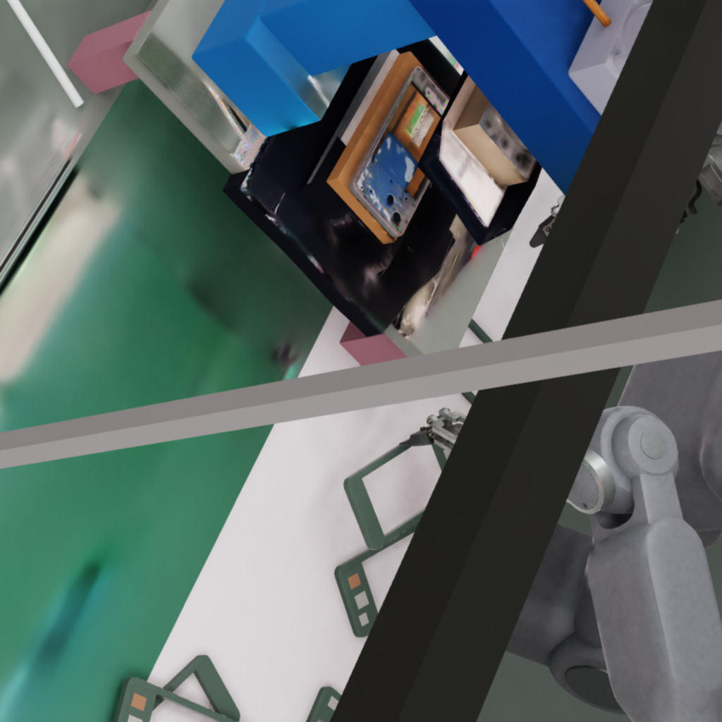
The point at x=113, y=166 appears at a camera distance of 2.02 metres.
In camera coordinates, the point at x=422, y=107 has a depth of 2.09 metres.
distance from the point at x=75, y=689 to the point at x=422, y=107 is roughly 0.65 metres
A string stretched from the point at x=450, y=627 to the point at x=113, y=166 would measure 1.19 metres.
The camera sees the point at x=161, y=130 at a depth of 2.07 metres.
